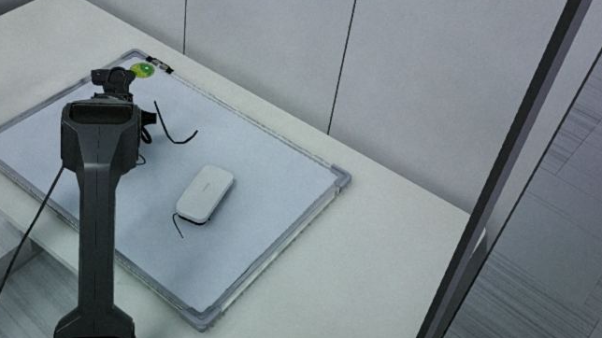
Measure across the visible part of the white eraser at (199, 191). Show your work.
Physical size ≈ 6.3 cm
Edges: (189, 184), (218, 204)
Size in pixels = √((218 - 189)² + (204 - 184)²) = 35 px
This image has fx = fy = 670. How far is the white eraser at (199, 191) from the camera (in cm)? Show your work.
Depth = focal length × physical size / size in pixels = 670 × 6.3 / 35 = 120.6 cm
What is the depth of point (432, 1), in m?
1.116
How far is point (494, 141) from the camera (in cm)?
116.9
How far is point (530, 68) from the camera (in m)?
1.056
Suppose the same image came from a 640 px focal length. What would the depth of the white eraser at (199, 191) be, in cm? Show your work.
Depth = focal length × physical size / size in pixels = 640 × 6.3 / 35 = 115.2 cm
